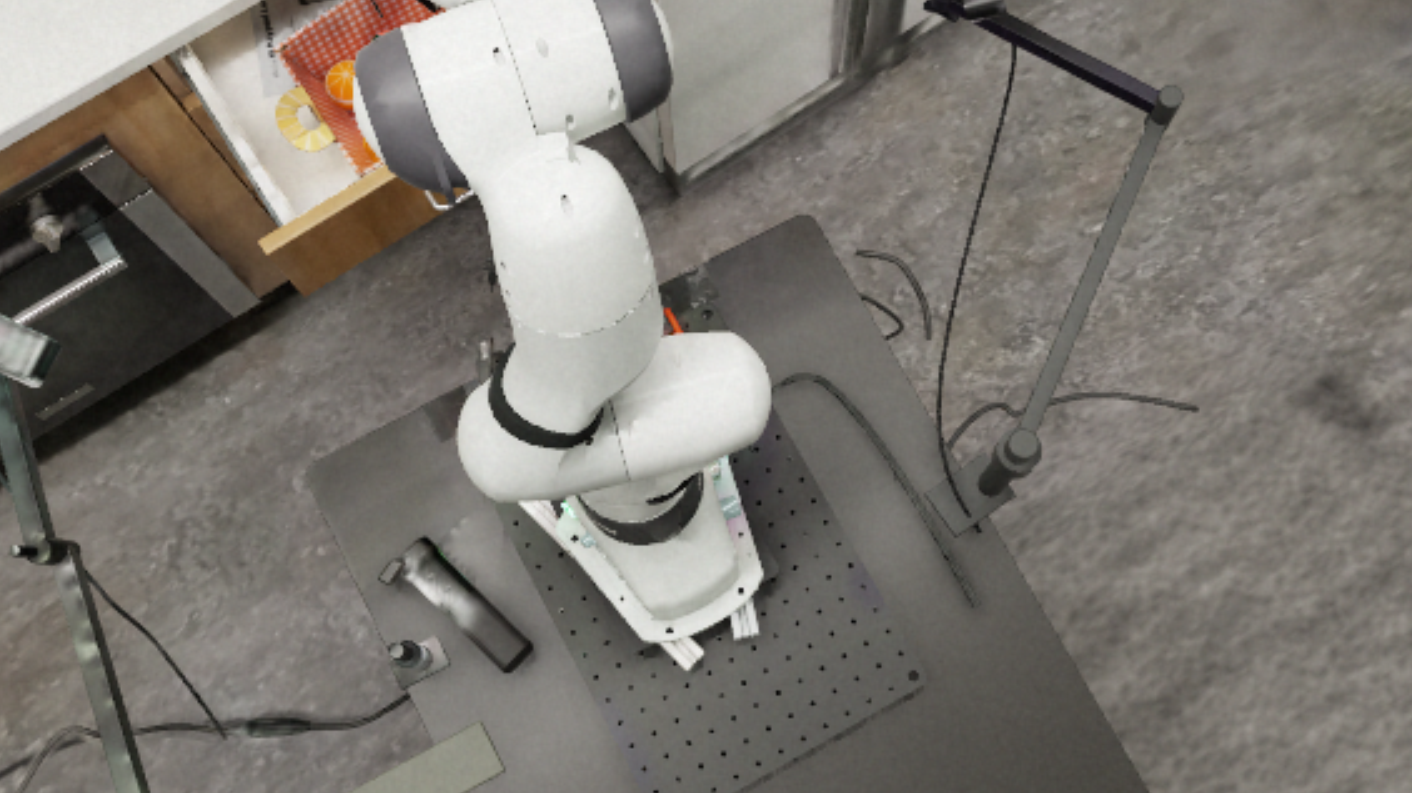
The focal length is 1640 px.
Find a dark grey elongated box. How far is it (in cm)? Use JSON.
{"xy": [464, 594], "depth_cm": 164.3}
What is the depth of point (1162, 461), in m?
2.49
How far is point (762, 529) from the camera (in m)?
1.68
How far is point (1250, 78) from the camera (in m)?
2.65
